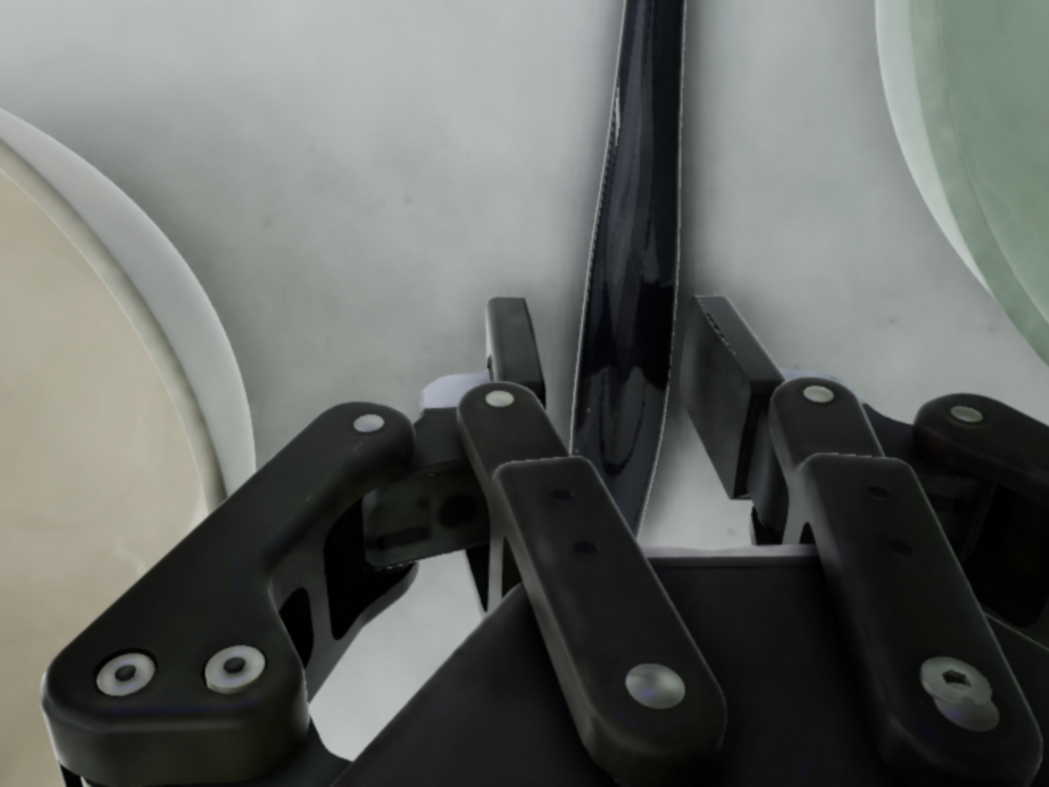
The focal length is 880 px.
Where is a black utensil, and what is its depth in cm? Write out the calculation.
Position in the image: (611, 363)
Edges: (593, 232), (679, 241)
Size in pixels = √((679 − 593)² + (241 − 232)²) = 86 px
True size ≈ 1.6 cm
Distance = focal length × true size ÷ size in pixels = 880 × 1.6 ÷ 86 = 16.4 cm
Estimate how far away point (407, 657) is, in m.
0.21
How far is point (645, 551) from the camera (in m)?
0.10
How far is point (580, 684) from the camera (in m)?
0.07
